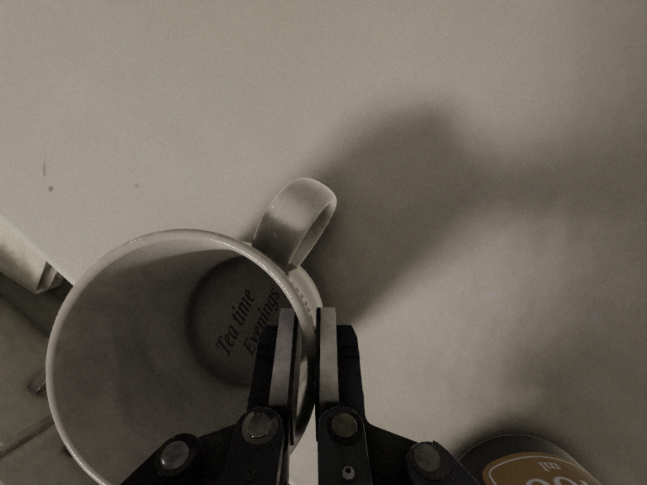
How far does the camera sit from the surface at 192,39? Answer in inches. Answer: 8.5 inches.
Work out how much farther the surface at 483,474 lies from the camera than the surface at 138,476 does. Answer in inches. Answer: 4.3 inches.
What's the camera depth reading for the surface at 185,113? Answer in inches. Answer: 8.5 inches.
